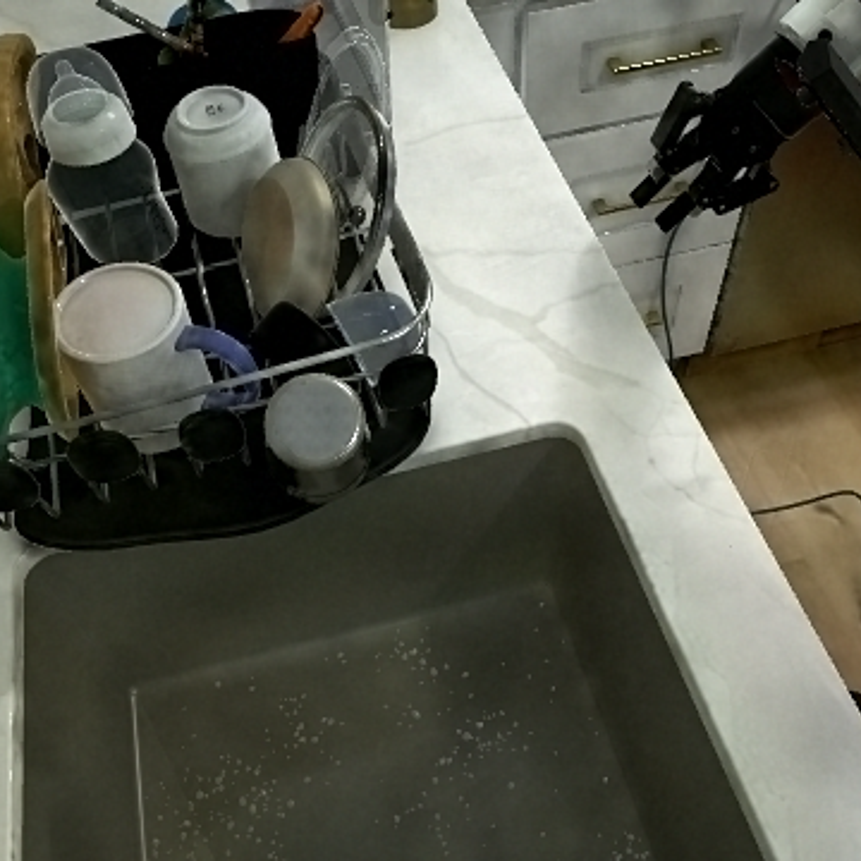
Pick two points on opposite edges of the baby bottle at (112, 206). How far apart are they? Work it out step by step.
Actual size: about 7.1 cm
Endpoints: (67, 222), (159, 190)
Size in pixels = sqrt((159 - 67)^2 + (222 - 190)^2) = 97 px
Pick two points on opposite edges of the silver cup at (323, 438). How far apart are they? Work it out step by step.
Actual size: about 6.2 cm
Endpoints: (263, 438), (370, 438)
Size in pixels = 370 - 263 = 107 px
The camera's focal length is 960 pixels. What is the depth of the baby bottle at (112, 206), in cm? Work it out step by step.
Distance = focal length * actual size / size in pixels = 960 * 7.1 / 97 = 70.3 cm
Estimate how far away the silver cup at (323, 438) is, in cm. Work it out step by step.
Distance = focal length * actual size / size in pixels = 960 * 6.2 / 107 = 55.6 cm
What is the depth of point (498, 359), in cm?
74.3
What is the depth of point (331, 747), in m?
0.801
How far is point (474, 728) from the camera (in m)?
0.805
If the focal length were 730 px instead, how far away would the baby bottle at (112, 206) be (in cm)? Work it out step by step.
Distance = focal length * actual size / size in pixels = 730 * 7.1 / 97 = 53.4 cm
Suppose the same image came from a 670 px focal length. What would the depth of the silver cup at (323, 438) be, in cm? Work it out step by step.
Distance = focal length * actual size / size in pixels = 670 * 6.2 / 107 = 38.8 cm
